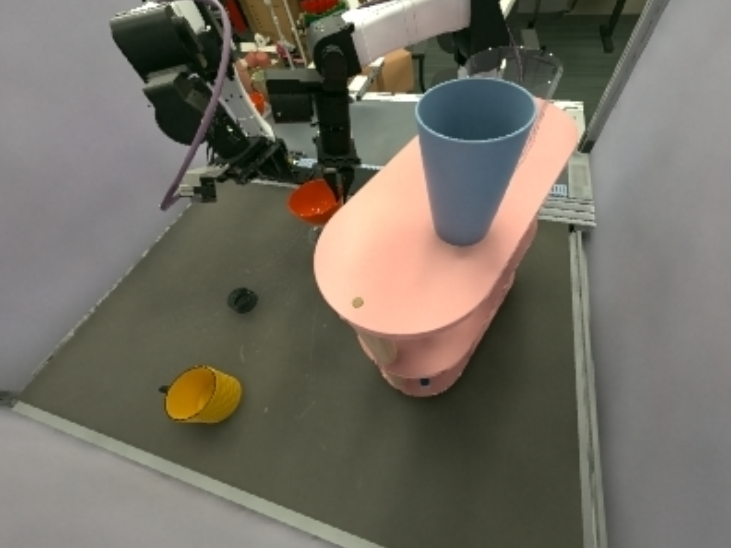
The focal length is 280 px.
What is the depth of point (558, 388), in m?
0.52
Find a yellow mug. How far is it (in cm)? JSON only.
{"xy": [187, 393], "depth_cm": 53.0}
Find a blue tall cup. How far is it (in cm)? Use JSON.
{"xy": [462, 161], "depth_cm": 17.8}
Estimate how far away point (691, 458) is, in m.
0.33
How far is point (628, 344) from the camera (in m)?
0.49
